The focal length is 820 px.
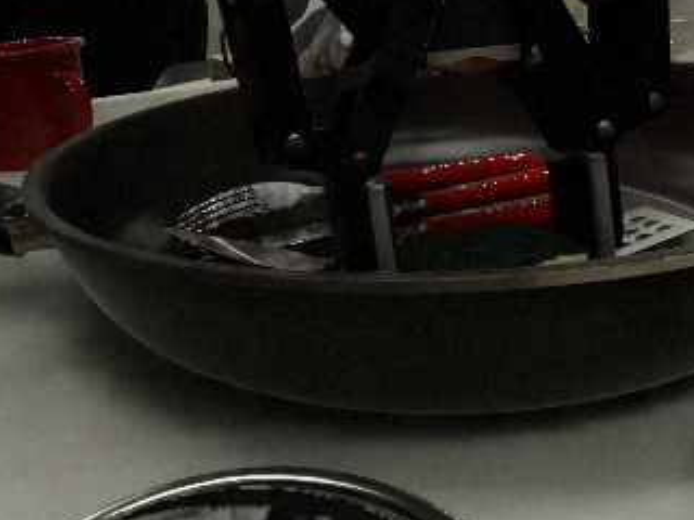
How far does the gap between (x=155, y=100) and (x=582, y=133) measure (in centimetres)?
45.6

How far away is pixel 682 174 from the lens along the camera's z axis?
38.7cm

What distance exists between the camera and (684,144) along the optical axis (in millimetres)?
393

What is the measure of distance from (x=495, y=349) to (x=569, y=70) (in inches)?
3.57

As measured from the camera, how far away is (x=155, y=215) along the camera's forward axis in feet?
1.248

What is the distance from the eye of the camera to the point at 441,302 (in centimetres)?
18.9

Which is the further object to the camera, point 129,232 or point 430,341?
point 129,232

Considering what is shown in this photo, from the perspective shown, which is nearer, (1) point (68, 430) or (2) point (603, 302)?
(2) point (603, 302)

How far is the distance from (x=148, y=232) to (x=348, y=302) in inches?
7.82

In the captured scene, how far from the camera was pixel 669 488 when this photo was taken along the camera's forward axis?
0.662 ft

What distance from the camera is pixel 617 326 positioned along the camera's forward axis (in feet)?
0.646

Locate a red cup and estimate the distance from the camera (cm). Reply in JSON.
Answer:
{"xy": [31, 122], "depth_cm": 52.3}

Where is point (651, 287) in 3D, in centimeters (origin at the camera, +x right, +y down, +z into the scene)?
(6.9, 0.6, 19.2)

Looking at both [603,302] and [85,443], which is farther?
[85,443]

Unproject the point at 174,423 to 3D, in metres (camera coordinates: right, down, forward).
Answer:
(-0.051, 0.048, 0.239)

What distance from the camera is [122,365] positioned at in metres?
0.274

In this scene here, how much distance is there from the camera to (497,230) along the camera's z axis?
0.270 meters

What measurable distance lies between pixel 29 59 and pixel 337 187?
0.363 metres
